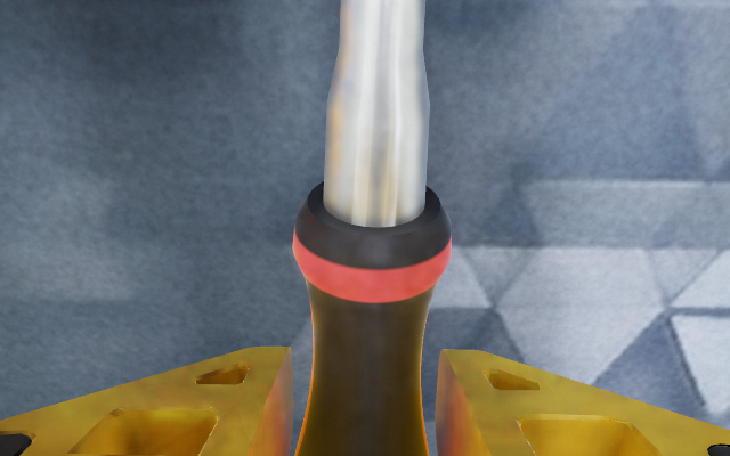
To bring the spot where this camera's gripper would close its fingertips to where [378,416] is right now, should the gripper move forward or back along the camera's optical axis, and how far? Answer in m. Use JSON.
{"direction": "back", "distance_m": 0.020}

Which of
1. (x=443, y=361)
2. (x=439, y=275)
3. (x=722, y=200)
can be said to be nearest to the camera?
(x=439, y=275)

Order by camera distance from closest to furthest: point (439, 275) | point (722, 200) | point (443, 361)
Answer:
point (439, 275) < point (443, 361) < point (722, 200)

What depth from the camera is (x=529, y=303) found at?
127mm

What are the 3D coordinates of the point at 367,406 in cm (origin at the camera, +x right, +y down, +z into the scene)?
(0.0, 1.9, 7.6)

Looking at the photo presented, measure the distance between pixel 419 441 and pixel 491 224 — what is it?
45 millimetres

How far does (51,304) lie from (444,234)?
85 mm

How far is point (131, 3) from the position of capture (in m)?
0.099

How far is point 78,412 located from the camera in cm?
7.2

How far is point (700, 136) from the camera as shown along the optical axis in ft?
0.361

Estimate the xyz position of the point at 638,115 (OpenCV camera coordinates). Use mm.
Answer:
(40, -16, 108)

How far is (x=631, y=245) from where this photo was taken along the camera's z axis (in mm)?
120

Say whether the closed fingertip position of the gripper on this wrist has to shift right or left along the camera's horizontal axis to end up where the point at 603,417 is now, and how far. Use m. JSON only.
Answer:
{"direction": "right", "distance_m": 0.024}

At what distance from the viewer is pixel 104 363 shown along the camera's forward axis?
133 millimetres

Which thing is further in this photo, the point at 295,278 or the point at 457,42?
the point at 295,278

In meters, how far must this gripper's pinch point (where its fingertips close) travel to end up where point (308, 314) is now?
0.032

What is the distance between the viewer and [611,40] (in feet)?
0.335

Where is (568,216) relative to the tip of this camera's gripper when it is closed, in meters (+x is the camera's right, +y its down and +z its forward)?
(0.033, -0.022, 0.020)

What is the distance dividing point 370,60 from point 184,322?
8.1 centimetres

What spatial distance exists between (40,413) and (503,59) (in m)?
0.073

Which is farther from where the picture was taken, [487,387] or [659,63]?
[659,63]

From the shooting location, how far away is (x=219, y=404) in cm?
7.4

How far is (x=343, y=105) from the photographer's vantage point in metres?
0.063

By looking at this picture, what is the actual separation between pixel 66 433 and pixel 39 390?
0.257 feet

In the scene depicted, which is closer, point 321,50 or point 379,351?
point 379,351

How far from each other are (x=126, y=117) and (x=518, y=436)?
0.073 metres

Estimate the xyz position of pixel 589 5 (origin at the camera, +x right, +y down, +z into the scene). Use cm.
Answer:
(3.0, -3.0, 10.0)
